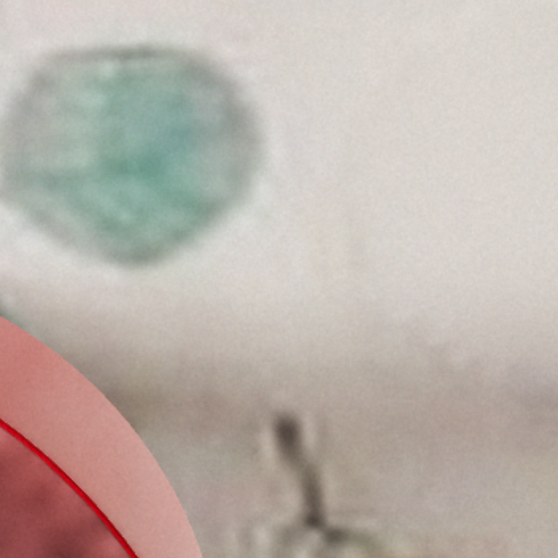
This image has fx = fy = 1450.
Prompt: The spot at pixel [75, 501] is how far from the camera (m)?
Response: 0.120 m.

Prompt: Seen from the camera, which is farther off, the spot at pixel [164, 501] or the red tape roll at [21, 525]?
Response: The spot at pixel [164, 501].

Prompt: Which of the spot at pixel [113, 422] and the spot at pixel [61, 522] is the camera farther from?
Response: The spot at pixel [113, 422].

